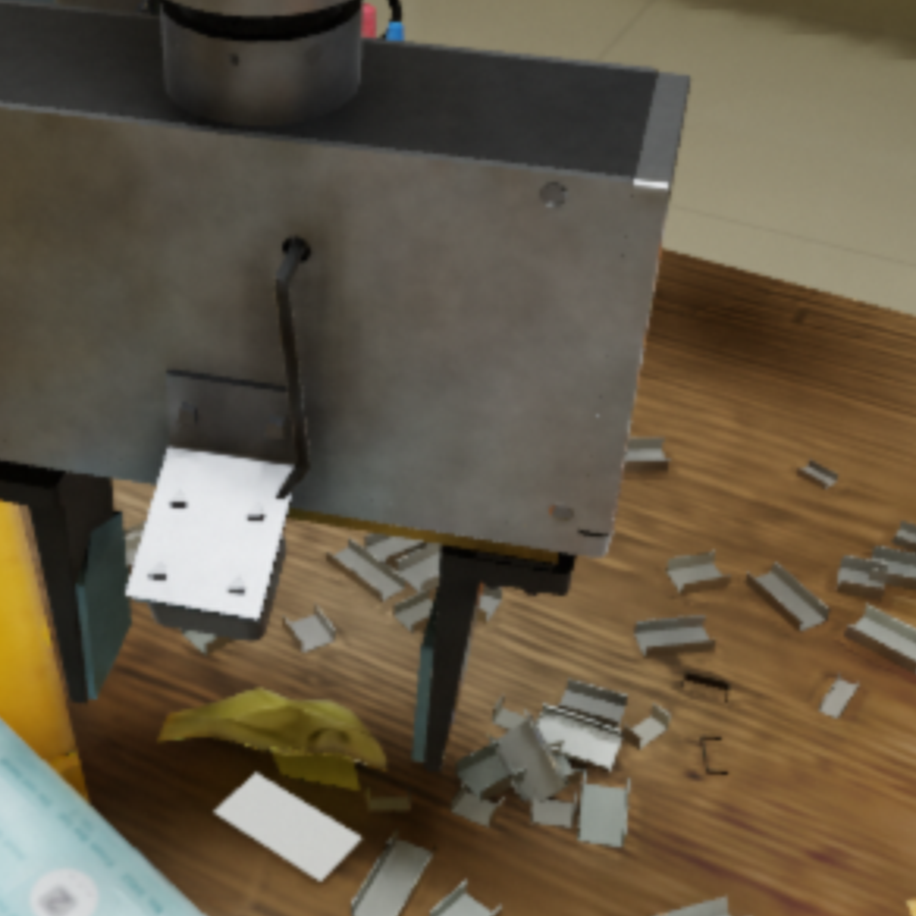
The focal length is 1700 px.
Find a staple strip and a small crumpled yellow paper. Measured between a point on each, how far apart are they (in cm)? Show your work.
Staple strip: at (387, 901), depth ≈ 41.8 cm
Small crumpled yellow paper: at (258, 719), depth ≈ 44.1 cm
Offset in the image plane ≈ 5.3 cm
Depth offset = 44.1 − 41.8 = 2.3 cm
Total distance = √(offset in the image plane² + depth offset²) = √(5.3² + 2.3²) = 5.8 cm
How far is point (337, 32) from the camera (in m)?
0.293
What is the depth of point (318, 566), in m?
0.510
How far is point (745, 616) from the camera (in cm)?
49.0
